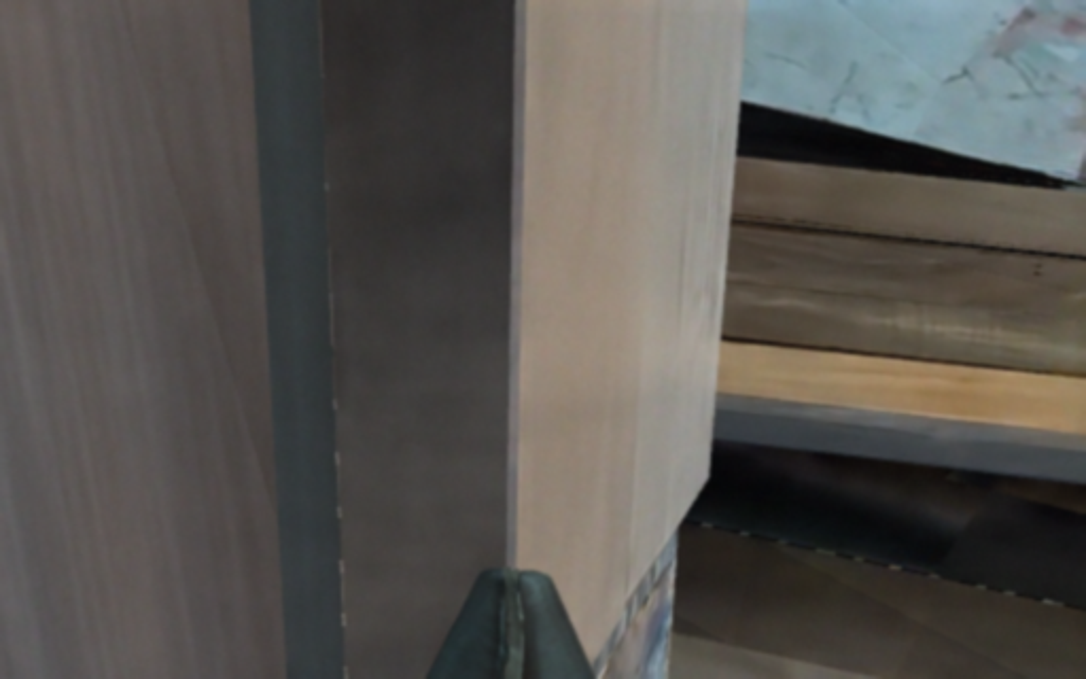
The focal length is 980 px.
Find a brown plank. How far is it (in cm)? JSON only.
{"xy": [824, 264], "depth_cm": 60.3}
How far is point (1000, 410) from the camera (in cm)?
58.4
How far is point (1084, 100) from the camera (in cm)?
67.7
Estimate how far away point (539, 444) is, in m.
0.15
